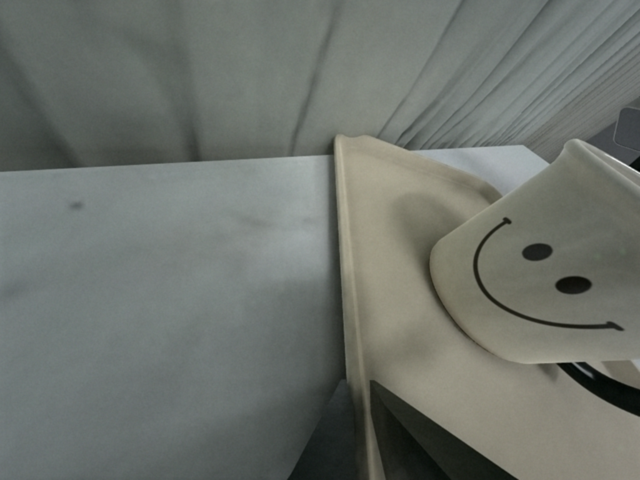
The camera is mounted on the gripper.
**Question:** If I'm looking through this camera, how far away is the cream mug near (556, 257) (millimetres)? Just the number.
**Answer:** 63

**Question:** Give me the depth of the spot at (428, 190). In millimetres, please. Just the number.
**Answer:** 169

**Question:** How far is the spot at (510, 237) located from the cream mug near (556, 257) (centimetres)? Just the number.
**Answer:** 1.4

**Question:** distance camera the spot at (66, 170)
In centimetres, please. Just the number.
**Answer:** 8.0

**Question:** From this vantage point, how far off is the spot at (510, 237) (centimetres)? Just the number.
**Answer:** 7.5

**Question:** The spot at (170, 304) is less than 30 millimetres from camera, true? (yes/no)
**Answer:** no

